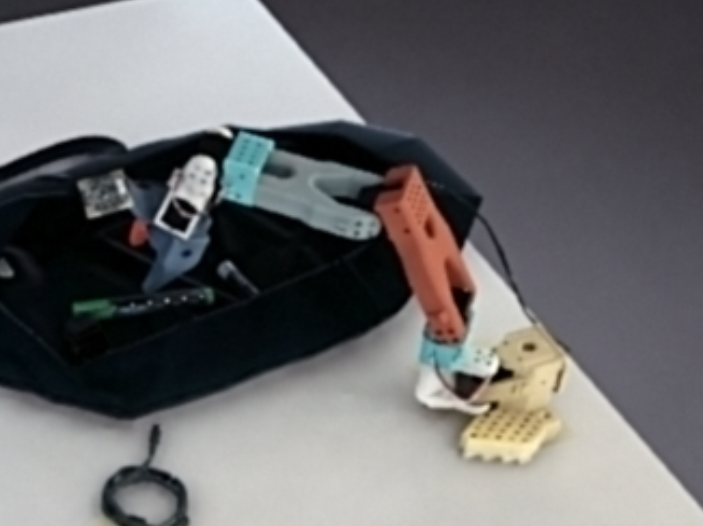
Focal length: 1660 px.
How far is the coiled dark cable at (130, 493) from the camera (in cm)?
136.6
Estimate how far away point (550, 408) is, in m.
1.433
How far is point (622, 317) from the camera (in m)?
2.637
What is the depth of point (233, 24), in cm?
188.7
